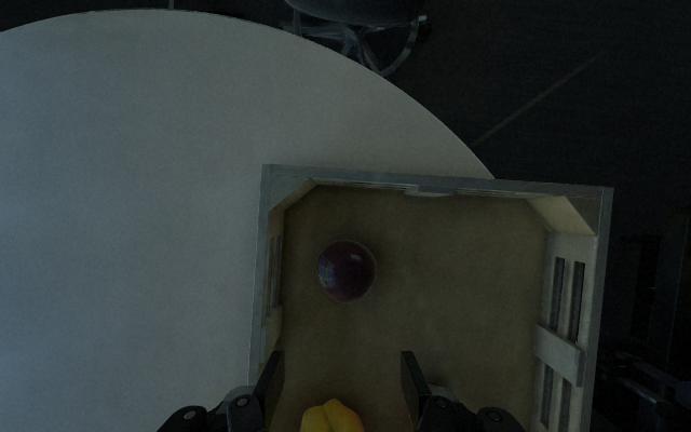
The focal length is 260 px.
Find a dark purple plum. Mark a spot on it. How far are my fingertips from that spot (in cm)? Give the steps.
Where the fingertips would meet: at (342, 355), depth ~ 15.9 cm
Dark purple plum: at (337, 262), depth ~ 21.1 cm
Ahead = object depth - fingertip depth = 21.1 - 15.9 = 5.2 cm
Right of the fingertips ~ -0.5 cm
Down from the fingertips ~ -4.8 cm
Straight-line distance = sqrt(ahead**2 + right**2 + down**2) = sqrt(5.2**2 + (-0.5)**2 + (-4.8)**2) = 7.1 cm
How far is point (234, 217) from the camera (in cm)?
26.5
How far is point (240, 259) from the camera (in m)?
0.266
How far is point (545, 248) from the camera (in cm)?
25.6
